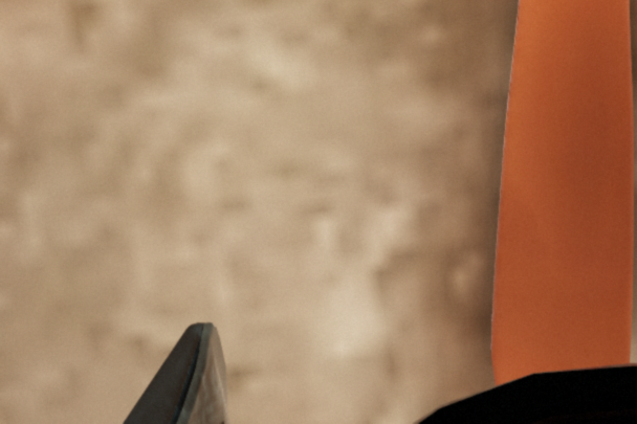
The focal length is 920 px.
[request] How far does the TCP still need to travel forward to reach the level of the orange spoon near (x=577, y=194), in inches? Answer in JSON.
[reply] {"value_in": 1.3}
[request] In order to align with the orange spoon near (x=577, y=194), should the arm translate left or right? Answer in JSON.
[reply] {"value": "right"}
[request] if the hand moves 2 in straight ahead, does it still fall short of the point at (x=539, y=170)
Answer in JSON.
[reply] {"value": false}
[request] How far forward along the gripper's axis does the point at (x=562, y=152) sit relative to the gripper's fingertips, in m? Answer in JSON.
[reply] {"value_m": 0.036}
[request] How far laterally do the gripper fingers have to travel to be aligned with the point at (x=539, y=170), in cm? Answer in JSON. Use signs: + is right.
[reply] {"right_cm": 1.4}
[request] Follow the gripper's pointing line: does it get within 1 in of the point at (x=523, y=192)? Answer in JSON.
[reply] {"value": true}
